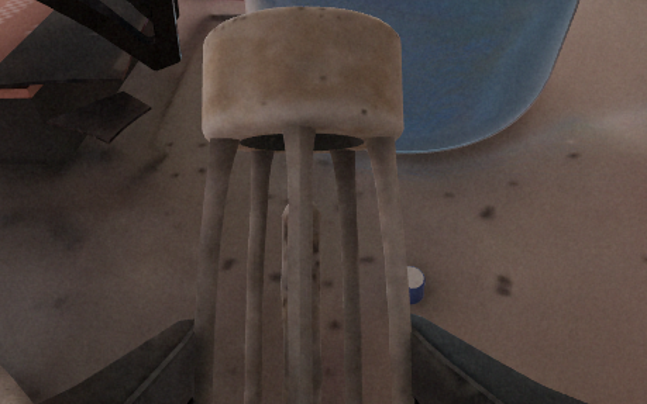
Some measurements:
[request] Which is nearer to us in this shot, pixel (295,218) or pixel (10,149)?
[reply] Pixel (295,218), I think.
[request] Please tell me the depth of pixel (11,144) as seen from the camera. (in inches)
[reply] 14.5 inches.
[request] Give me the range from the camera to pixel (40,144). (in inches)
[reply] About 14.5 inches from the camera.
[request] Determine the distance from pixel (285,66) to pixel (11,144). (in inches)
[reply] Roughly 15.6 inches in a straight line.
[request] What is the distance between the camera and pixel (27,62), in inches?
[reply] Approximately 13.0 inches.
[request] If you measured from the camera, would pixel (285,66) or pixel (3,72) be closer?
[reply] Should be pixel (285,66).
